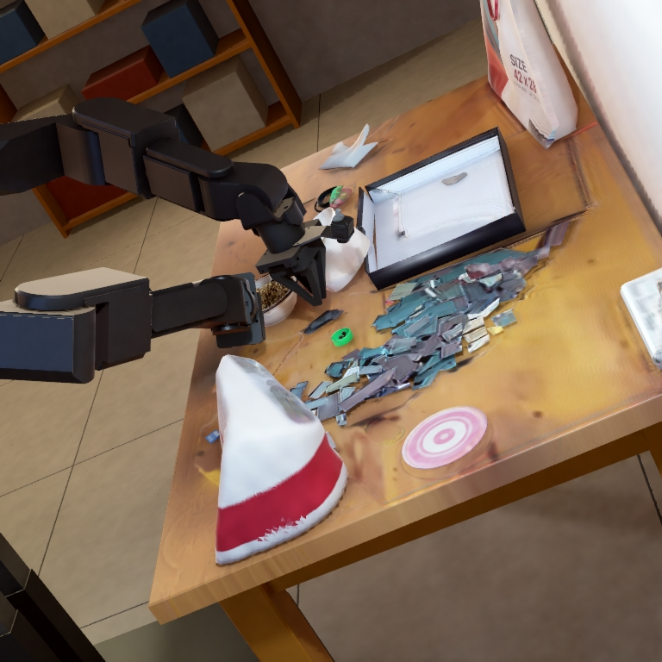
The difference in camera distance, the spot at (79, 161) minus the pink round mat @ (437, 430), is 0.37m.
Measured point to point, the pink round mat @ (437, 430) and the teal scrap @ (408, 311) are 0.29m apart.
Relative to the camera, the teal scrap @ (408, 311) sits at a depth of 1.73m.
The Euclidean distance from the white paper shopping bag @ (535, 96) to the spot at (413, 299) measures 0.47m.
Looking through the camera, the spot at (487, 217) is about 1.87m away.
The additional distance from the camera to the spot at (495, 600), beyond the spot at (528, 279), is 0.66m.
